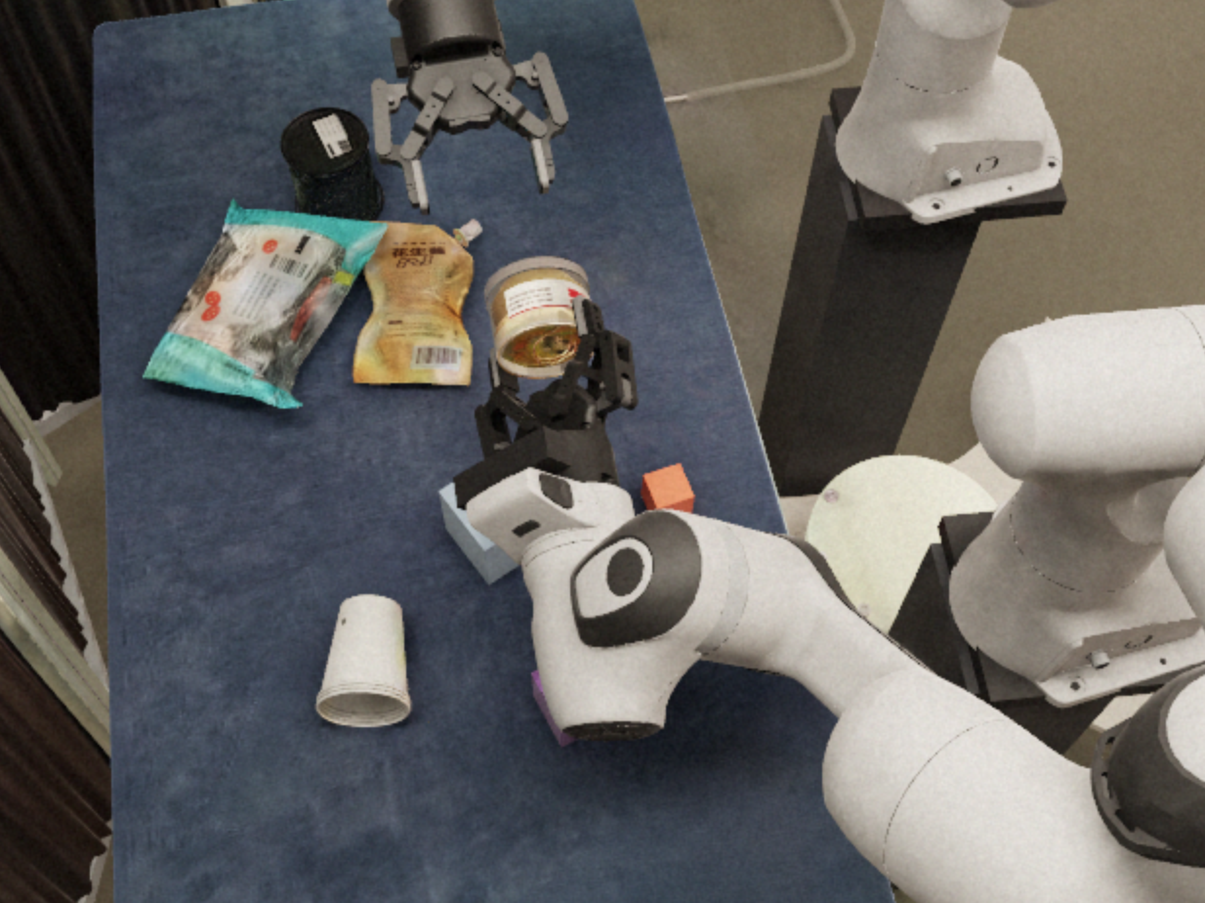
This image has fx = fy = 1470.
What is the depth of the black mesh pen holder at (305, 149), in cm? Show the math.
Real size ~ 7.9 cm
Edge pixels: (291, 177), (370, 158)
Size in the image = sqrt((370 - 291)**2 + (177 - 158)**2) = 81 px
Distance from the camera = focal length * real size / size in the image = 1470 * 7.9 / 81 = 143.4 cm
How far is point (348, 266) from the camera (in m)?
1.395
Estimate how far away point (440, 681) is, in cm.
122.1
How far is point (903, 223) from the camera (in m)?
1.452
